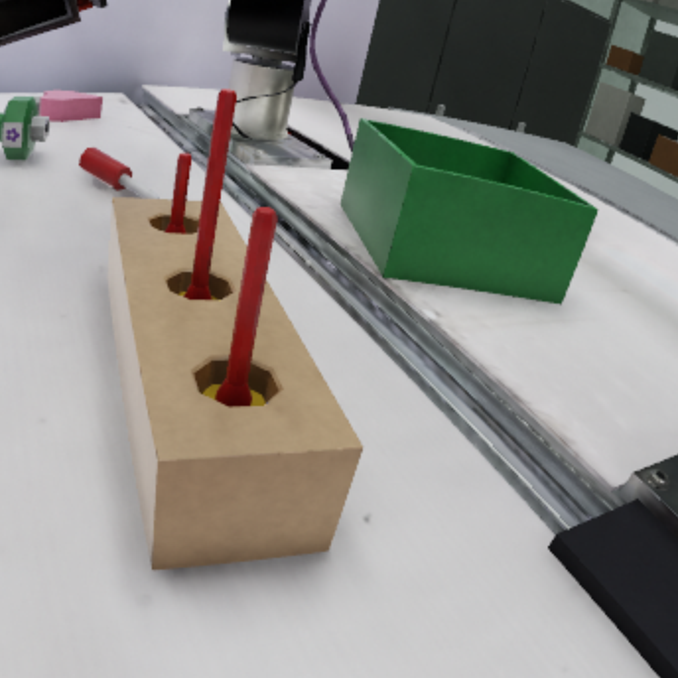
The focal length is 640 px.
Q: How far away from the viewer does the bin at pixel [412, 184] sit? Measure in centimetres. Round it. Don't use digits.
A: thirty-five centimetres
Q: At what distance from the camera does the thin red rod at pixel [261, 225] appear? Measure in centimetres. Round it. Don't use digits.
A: sixteen centimetres
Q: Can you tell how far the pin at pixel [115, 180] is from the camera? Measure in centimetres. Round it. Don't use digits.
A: forty-two centimetres
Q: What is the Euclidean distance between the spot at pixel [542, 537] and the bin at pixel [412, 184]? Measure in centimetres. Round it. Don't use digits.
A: twenty-one centimetres
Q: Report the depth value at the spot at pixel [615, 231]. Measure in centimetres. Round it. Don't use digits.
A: sixty-six centimetres
